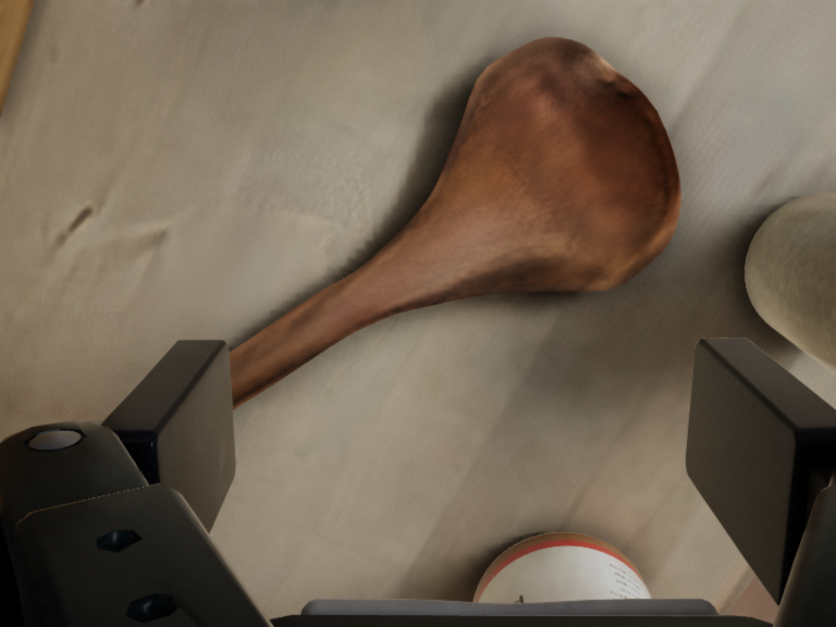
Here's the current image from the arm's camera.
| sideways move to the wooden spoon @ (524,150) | Right: 2.3 centimeters |
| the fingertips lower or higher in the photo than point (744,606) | Higher |
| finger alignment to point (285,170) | Left: 4.5 centimeters, up: 1.9 centimeters |
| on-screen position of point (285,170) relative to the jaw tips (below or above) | Above |
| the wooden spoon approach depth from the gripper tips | 12.6 centimeters |
